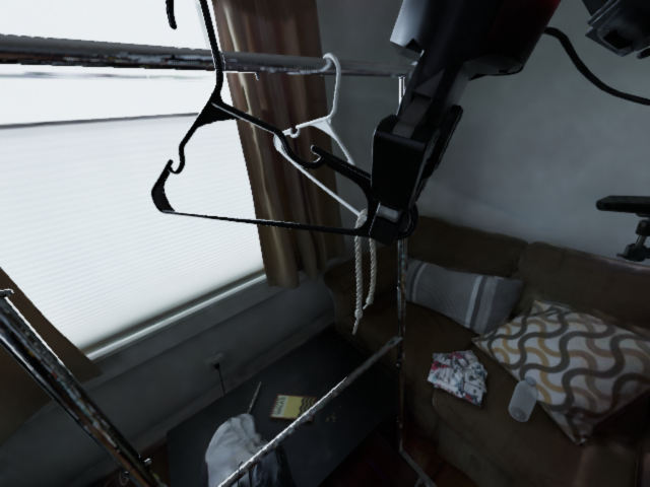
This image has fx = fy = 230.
How far does the camera sit from the striped pillow at pixel (x=462, y=291)? Roughly is fine. 132 cm
Need to know if the clothes rack at pixel (x=37, y=362) is further from the camera than the white coat hanger at pixel (x=327, y=127). Write 1 for yes and 0 for no. 0
From this vantage point, how far off is the patterned pillow at pixel (x=603, y=385)? Roughly is fine. 82 cm
The white floral cloth at pixel (x=450, y=368) and the black coat hanger at pixel (x=226, y=113): which one is nearer to the camera? the black coat hanger
Can you tell if the white rope at pixel (x=359, y=311) is more than 20 cm away from the camera? Write 1 for yes and 0 for no. 1
What's the camera depth reading for the surface at (x=520, y=188)? Roughly is fine. 149 cm
Find the depth of the surface at (x=317, y=289). Roughly is fine. 188 cm
Depth-wise, the surface at (x=184, y=424) or the surface at (x=524, y=107): which comes first? the surface at (x=184, y=424)
